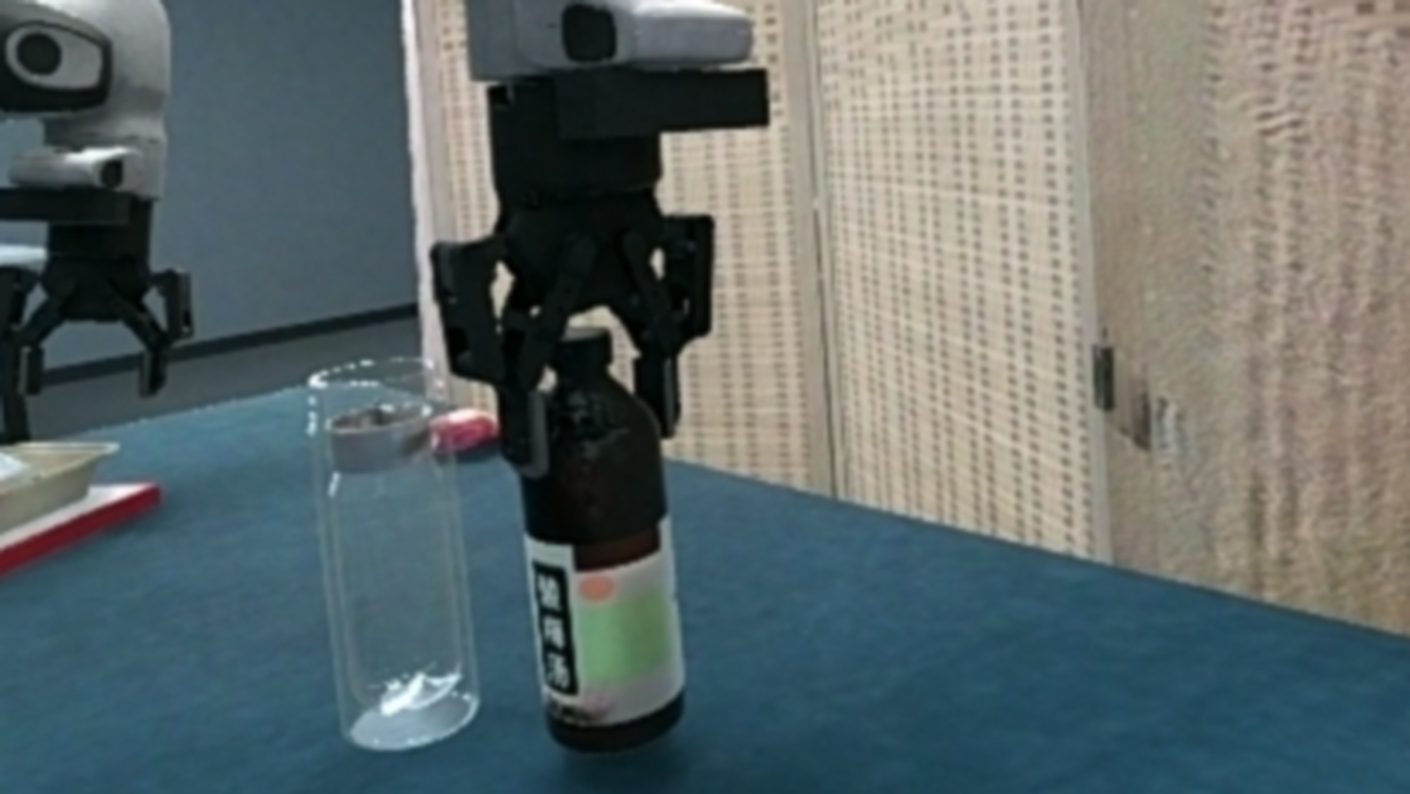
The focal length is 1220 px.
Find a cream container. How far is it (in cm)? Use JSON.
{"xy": [1, 509], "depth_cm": 92.5}
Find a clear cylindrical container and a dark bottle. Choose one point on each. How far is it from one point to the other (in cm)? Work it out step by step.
Clear cylindrical container: pixel (417, 676), depth ≈ 59.6 cm
Dark bottle: pixel (611, 591), depth ≈ 53.3 cm
Difference across the image ≈ 12.1 cm
Depth difference = 59.6 − 53.3 = 6.3 cm
Total distance = √(difference across the image² + depth difference²) = √(12.1² + 6.3²) = 13.6 cm
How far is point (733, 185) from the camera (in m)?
1.277
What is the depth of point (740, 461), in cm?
131.3
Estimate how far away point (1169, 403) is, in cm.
78.2
